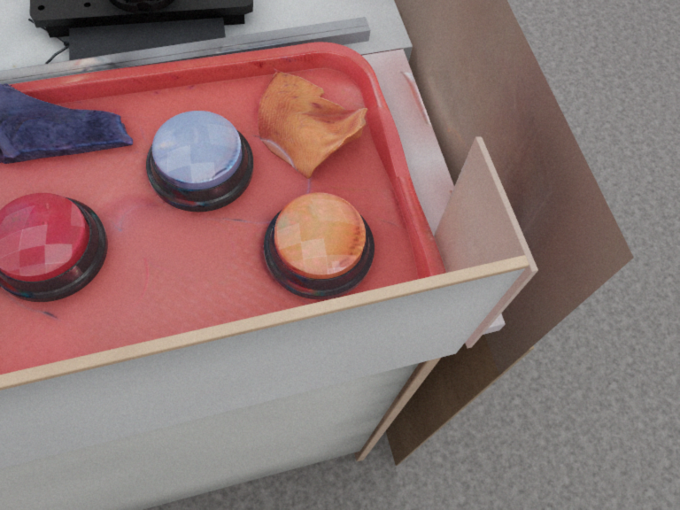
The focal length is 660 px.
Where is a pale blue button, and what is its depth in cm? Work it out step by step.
Position in the image: (201, 157)
Edges: (161, 126), (234, 199)
Apparent size = sqrt((234 - 161)^2 + (199 - 126)^2) = 103 px
Actual size: about 8.4 cm
Depth = focal length * actual size / apparent size = 660 * 8.4 / 103 = 53.8 cm
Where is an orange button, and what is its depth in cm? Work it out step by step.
Position in the image: (306, 240)
Edges: (280, 209), (356, 285)
Apparent size = sqrt((356 - 280)^2 + (285 - 209)^2) = 107 px
Actual size: about 8.3 cm
Depth = focal length * actual size / apparent size = 660 * 8.3 / 107 = 51.2 cm
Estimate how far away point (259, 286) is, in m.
0.515
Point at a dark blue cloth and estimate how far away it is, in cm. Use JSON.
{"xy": [22, 119], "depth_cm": 53.9}
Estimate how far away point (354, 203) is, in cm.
55.3
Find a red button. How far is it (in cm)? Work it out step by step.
Position in the image: (46, 251)
Edges: (54, 194), (54, 300)
Apparent size = 300 - 194 = 106 px
Actual size: about 8.1 cm
Depth = focal length * actual size / apparent size = 660 * 8.1 / 106 = 50.4 cm
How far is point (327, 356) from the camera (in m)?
0.442
